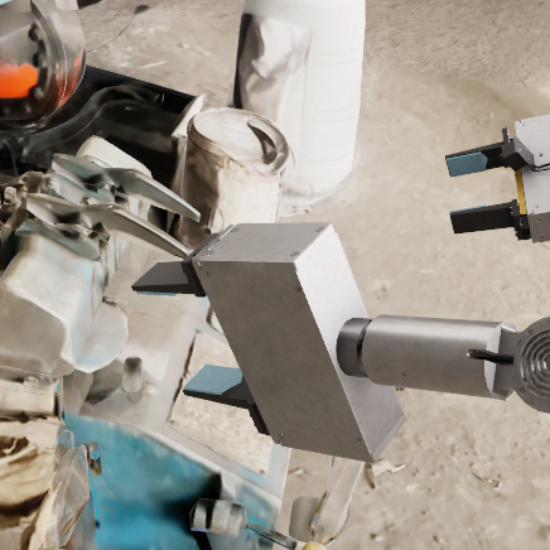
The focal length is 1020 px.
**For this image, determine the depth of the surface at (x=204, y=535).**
Estimated at 881 mm.

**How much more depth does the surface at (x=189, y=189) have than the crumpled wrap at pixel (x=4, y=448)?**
By about 1839 mm.

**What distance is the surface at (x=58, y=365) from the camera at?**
782 mm, roughly.

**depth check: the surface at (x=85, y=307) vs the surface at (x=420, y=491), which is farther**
The surface at (x=420, y=491).

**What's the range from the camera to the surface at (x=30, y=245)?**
Its depth is about 797 mm.

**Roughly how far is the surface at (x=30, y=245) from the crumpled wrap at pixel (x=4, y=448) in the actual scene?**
160 mm or so.

